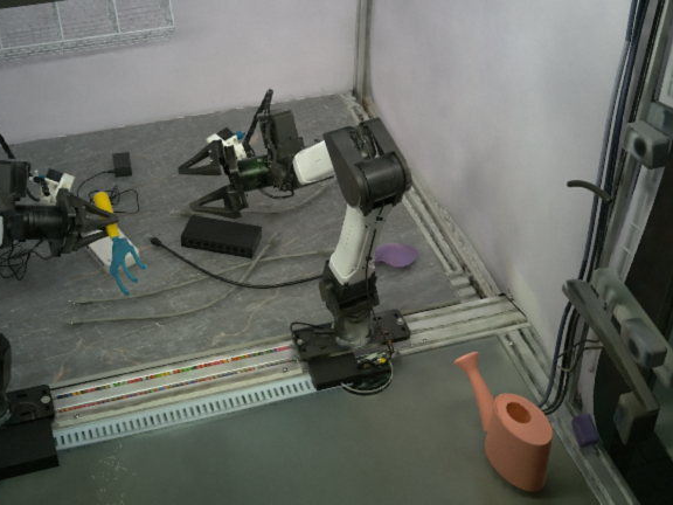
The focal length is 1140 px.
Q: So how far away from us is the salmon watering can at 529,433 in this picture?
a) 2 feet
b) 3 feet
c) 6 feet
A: c
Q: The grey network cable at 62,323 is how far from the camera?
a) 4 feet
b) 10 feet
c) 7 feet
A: c
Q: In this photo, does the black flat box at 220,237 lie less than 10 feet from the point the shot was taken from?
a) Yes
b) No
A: a
